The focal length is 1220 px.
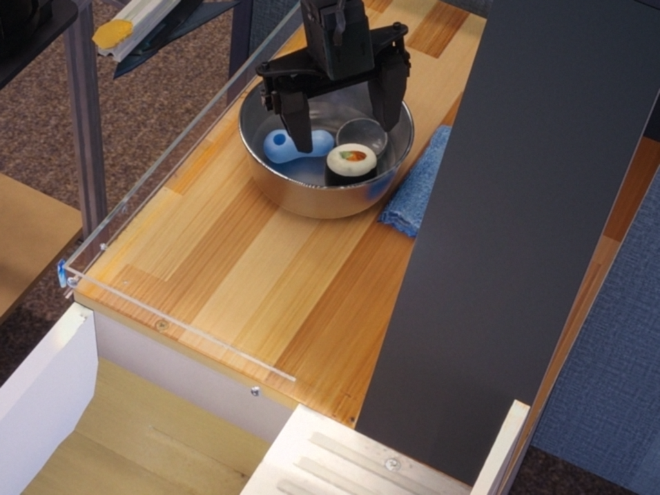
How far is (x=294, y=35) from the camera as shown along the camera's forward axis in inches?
36.69

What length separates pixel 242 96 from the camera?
2.902 feet

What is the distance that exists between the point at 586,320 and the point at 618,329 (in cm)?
3.1

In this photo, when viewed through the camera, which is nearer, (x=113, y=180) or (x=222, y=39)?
(x=113, y=180)

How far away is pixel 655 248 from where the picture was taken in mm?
1082

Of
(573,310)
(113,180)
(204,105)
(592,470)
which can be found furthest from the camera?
(204,105)

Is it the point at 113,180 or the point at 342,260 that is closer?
the point at 342,260

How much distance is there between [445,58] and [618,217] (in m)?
0.19

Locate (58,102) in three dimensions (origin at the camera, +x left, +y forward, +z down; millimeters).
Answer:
(355, 1602, -190)

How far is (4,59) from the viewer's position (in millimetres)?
874

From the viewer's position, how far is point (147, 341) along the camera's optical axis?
760mm

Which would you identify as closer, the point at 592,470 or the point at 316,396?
the point at 316,396

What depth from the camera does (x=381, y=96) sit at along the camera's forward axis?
77.9 centimetres

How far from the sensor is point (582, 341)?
1.20 metres

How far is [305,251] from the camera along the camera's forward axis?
79.7cm

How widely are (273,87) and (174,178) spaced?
113 mm

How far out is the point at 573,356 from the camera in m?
1.22

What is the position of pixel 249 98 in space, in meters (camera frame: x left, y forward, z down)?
(0.054, 0.820, -0.100)

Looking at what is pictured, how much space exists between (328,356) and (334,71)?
0.17 metres

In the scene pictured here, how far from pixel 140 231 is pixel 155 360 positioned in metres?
0.09

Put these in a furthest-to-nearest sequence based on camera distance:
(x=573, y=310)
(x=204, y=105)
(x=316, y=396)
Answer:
(x=204, y=105)
(x=573, y=310)
(x=316, y=396)

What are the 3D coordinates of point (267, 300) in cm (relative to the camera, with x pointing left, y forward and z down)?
(3.9, 76.8, 3.3)

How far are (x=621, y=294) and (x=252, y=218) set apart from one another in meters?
0.46
